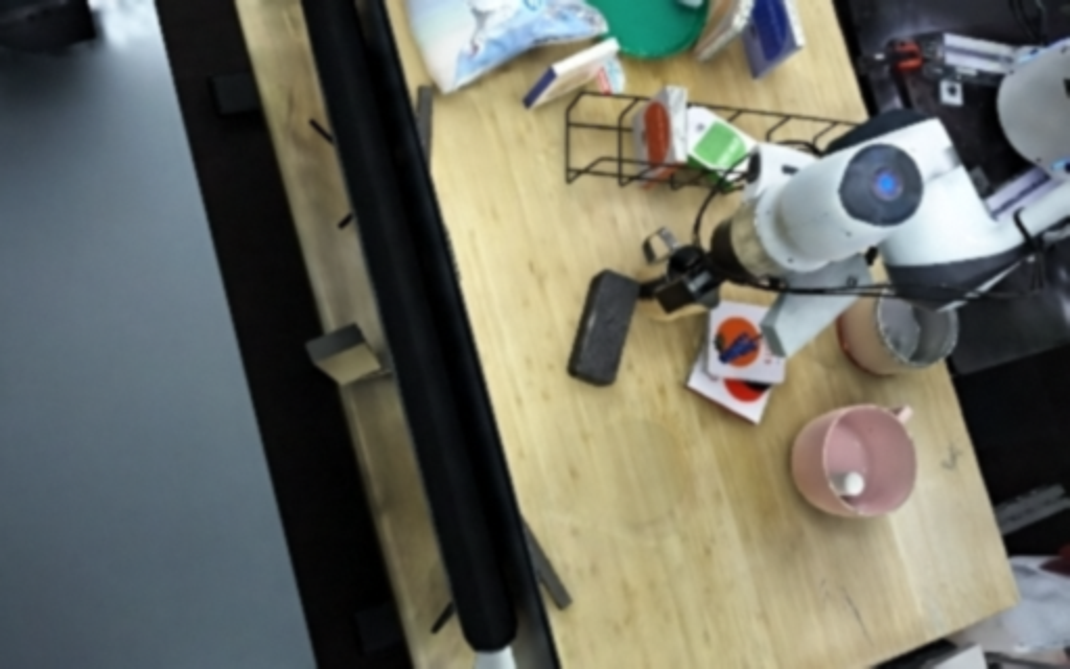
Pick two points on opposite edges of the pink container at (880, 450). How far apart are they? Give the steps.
Actual span ≈ 14.2 cm
Edges: (792, 460), (917, 460)
Span in the image = 917 − 792 = 125 px
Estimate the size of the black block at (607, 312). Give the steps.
Actual span ≈ 13.0 cm
Edges: (588, 384), (618, 273)
Span in the image = √((618 − 588)² + (384 − 273)²) = 115 px
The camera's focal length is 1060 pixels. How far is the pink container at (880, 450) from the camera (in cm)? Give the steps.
Distance from the camera = focal length × actual span / span in the image = 1060 × 14.2 / 125 = 120.4 cm
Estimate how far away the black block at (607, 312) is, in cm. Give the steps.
Distance from the camera = focal length × actual span / span in the image = 1060 × 13.0 / 115 = 119.8 cm
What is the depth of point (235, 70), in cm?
188.9
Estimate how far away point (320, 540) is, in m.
1.798
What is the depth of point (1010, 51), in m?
1.431
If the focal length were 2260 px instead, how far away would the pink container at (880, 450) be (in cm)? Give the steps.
Distance from the camera = focal length × actual span / span in the image = 2260 × 14.2 / 125 = 256.7 cm
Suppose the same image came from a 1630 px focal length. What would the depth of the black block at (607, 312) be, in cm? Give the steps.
Distance from the camera = focal length × actual span / span in the image = 1630 × 13.0 / 115 = 184.3 cm
